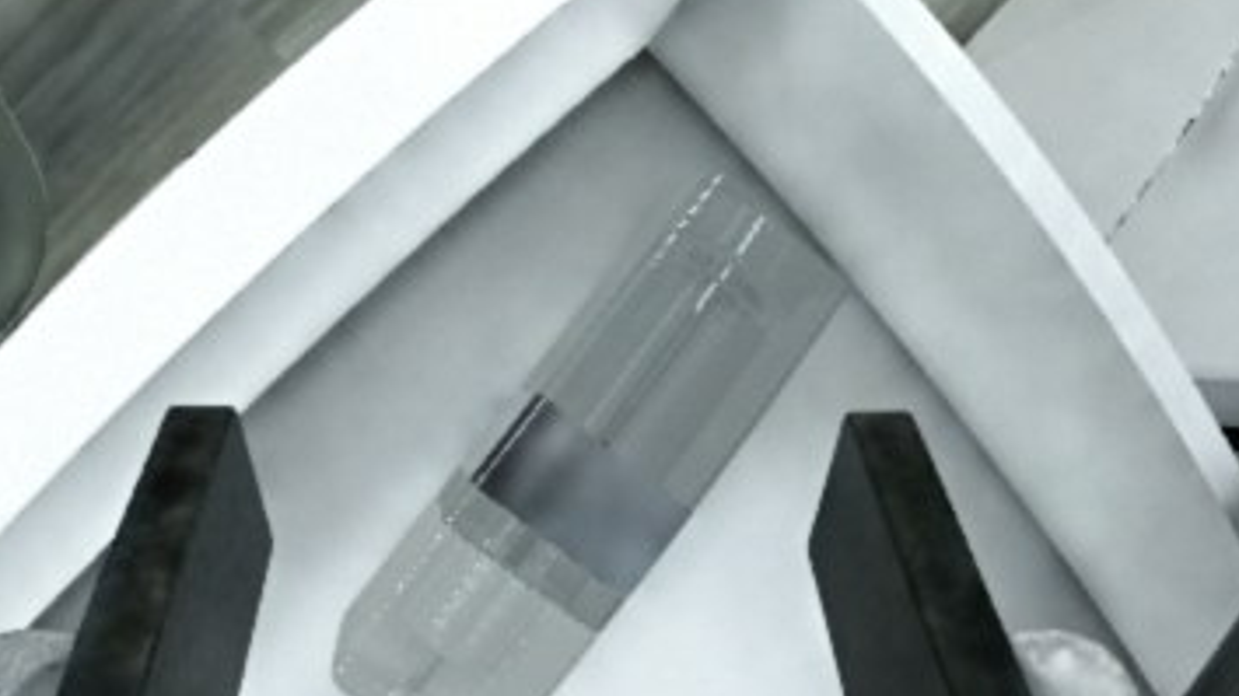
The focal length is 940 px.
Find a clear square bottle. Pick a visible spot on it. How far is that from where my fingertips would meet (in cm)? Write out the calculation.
Where the fingertips would meet: at (542, 444), depth ≈ 9.9 cm
Clear square bottle: at (586, 473), depth ≈ 21.3 cm
Forward = object depth - fingertip depth = 21.3 - 9.9 = 11.4 cm
Right of the fingertips ≈ 1.2 cm
Down from the fingertips ≈ 1.9 cm
Distance = √(forward² + right² + down²) = √(11.4² + 1.2² + 1.9²) = 11.6 cm
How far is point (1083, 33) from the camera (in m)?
0.57
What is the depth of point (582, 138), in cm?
26.3
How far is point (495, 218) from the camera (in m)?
0.26
